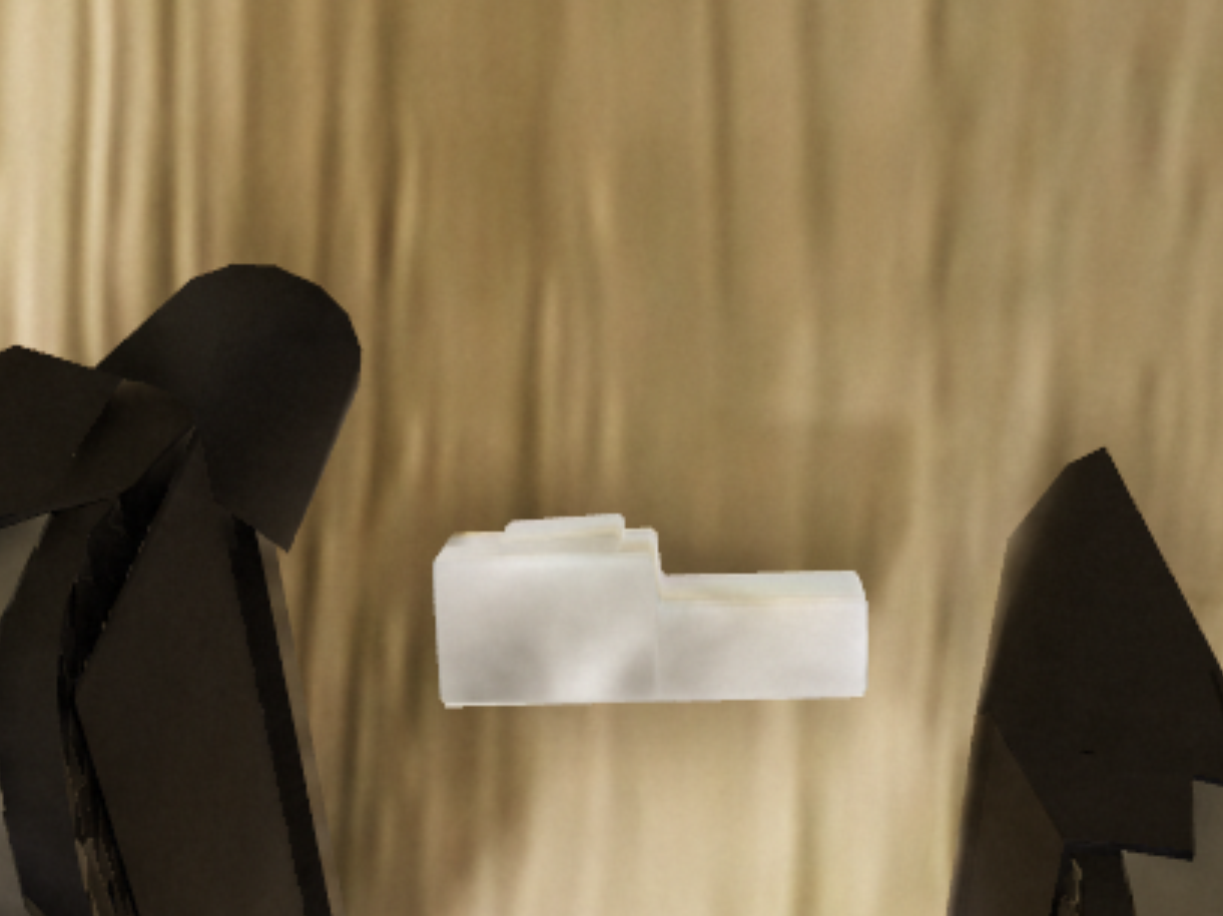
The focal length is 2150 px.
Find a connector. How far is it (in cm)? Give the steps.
Position in the image: (662, 635)
Endpoints: (436, 612), (864, 602)
Size in pixels = sqrt((864 - 436)^2 + (612 - 602)^2) = 428 px
True size: about 2.5 cm
Depth = focal length * true size / size in pixels = 2150 * 2.5 / 428 = 12.6 cm
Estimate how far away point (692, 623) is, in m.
0.128
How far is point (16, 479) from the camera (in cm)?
9.0
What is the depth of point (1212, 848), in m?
0.103
